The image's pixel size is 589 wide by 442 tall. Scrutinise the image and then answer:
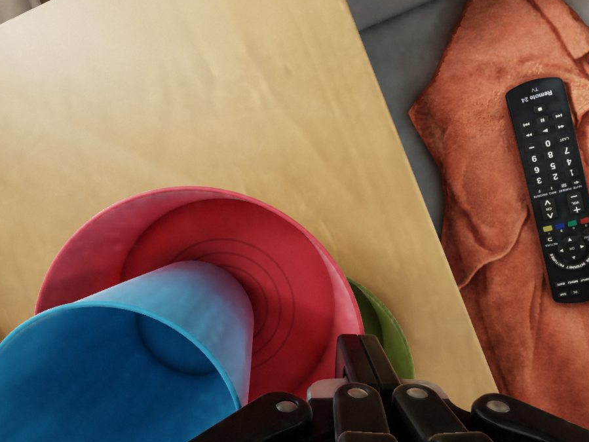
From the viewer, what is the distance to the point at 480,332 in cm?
47.6

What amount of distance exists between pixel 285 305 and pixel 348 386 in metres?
0.092

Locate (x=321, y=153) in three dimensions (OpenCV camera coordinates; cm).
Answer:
(1.5, -3.8, 26.7)

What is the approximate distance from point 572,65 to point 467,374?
31.9 centimetres

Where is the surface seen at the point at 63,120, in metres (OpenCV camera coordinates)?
(-0.134, -0.058, 0.276)

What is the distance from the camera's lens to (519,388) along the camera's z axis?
47.6cm

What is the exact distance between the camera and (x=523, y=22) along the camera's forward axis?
0.430 m

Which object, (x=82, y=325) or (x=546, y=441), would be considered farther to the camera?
(x=82, y=325)

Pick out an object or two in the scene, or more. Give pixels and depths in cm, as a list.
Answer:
- black tv remote [557,223]: 44.6 cm

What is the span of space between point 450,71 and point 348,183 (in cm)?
24.3

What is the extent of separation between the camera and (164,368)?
0.215 metres

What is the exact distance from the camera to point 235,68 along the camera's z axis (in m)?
0.265

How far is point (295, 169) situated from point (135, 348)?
125 mm

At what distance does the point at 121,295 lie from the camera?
0.133 meters

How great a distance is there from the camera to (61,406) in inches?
6.43

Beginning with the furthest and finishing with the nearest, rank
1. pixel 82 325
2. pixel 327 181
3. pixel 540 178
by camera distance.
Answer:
pixel 540 178 > pixel 327 181 > pixel 82 325

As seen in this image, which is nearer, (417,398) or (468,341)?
(417,398)

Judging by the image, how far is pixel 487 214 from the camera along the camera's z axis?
469 millimetres
